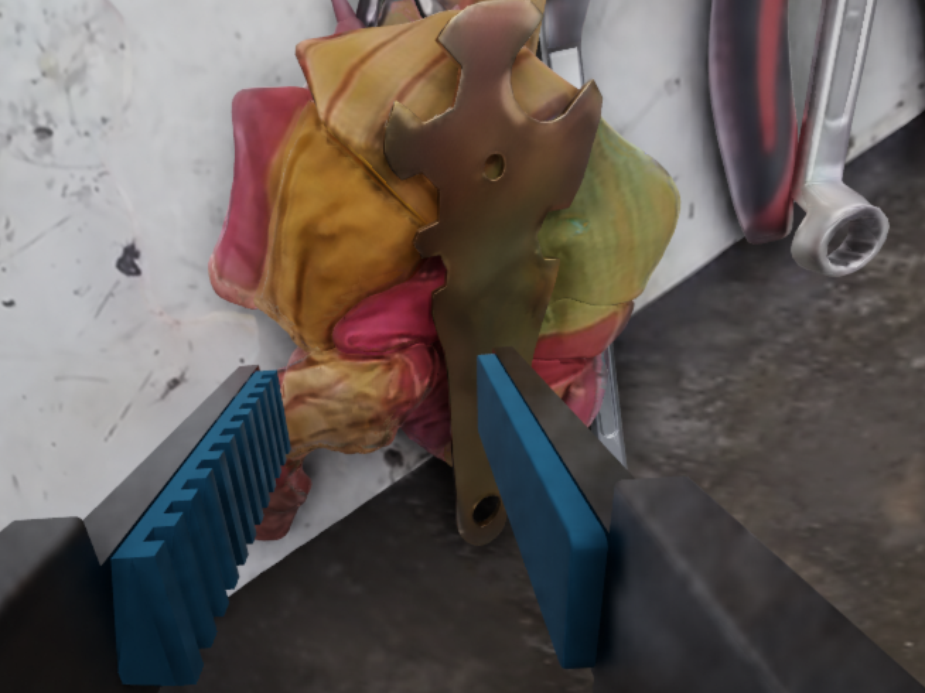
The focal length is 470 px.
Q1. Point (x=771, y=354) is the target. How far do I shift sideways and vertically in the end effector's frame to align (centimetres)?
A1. right: 13.8 cm, down: 1.8 cm

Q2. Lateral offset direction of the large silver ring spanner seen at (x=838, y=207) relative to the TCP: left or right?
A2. right

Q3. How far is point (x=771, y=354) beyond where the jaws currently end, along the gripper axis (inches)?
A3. 3.1 in

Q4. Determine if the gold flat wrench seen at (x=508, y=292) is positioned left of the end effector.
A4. no

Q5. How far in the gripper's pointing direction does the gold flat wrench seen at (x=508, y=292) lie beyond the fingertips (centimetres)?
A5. 5.1 cm

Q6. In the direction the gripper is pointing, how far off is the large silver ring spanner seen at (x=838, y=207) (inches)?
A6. 2.1 in

